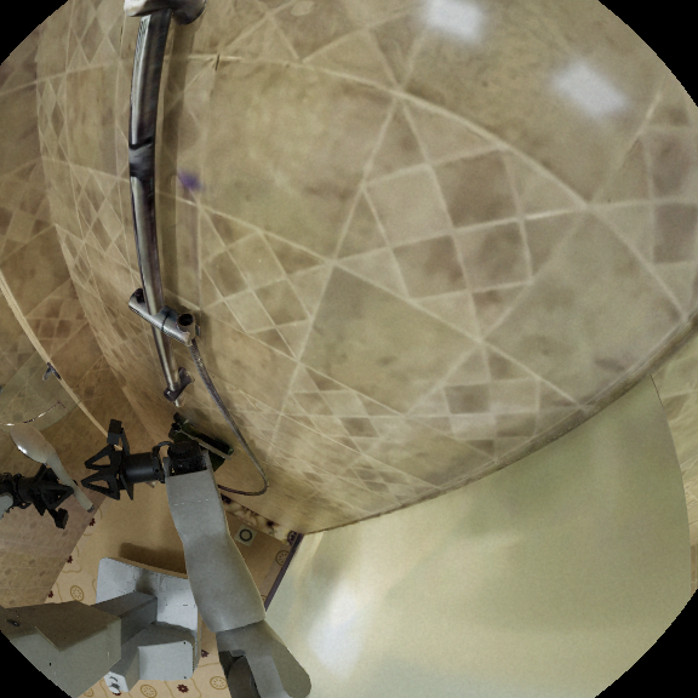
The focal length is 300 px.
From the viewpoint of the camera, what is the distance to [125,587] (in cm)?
76.5

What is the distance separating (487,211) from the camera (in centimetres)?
17.9

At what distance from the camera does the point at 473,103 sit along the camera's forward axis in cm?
13.3

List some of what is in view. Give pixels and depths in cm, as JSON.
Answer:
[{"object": "shower slide rail", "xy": [144, 190], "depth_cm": 20.6}, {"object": "slide bracket holder", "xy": [170, 316], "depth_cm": 33.1}, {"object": "metal shower hose", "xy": [209, 383], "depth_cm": 43.0}, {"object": "glass corner shelf", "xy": [21, 400], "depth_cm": 44.2}]

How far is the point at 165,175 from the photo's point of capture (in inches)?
9.20

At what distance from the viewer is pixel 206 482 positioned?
1.426 ft

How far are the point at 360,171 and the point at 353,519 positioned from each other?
2.900 feet

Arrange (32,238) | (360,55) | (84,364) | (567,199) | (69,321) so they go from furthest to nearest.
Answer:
(84,364), (69,321), (32,238), (567,199), (360,55)

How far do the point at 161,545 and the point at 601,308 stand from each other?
1854mm

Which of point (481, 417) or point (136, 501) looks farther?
point (136, 501)

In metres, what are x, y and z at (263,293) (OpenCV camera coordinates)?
(-0.090, -0.058, 0.305)

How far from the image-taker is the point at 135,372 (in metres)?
0.65

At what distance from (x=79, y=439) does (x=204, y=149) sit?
1287 mm

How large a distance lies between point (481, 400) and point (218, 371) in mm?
387

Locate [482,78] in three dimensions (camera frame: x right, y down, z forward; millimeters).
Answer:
(85, -164, 118)

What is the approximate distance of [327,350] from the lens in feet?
1.09

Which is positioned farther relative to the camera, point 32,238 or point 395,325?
point 32,238

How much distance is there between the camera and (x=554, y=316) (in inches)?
8.28
